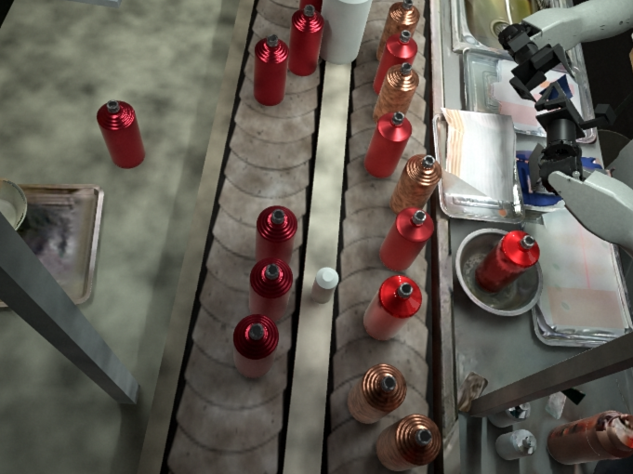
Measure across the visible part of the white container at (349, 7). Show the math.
Physical size ≈ 11.3 cm
Endpoints: (322, 3), (368, 11)
Size in the image = sqrt((368 - 322)^2 + (11 - 3)^2) = 47 px
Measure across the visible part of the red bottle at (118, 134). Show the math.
Physical size ≈ 7.9 cm
Endpoints: (104, 140), (139, 128)
Size in the image = sqrt((139 - 104)^2 + (140 - 128)^2) = 37 px
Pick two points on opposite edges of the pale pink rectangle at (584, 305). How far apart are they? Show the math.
Physical size ≈ 9.0 cm
Endpoints: (583, 326), (586, 289)
Size in the image = sqrt((586 - 583)^2 + (326 - 289)^2) = 37 px
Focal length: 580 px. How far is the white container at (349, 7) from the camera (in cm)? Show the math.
Depth = focal length * physical size / size in the image = 580 * 11.3 / 47 = 139.4 cm
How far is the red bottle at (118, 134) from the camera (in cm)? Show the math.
Depth = focal length * physical size / size in the image = 580 * 7.9 / 37 = 123.8 cm
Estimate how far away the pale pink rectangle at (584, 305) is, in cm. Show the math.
Depth = focal length * physical size / size in the image = 580 * 9.0 / 37 = 141.1 cm
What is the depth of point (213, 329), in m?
1.163
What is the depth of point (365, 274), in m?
1.268
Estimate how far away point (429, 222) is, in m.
1.164
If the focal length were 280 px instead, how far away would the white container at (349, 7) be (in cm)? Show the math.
Depth = focal length * physical size / size in the image = 280 * 11.3 / 47 = 67.3 cm
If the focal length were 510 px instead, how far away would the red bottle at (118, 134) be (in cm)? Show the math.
Depth = focal length * physical size / size in the image = 510 * 7.9 / 37 = 108.9 cm
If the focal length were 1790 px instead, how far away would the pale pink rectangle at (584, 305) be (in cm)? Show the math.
Depth = focal length * physical size / size in the image = 1790 * 9.0 / 37 = 435.4 cm
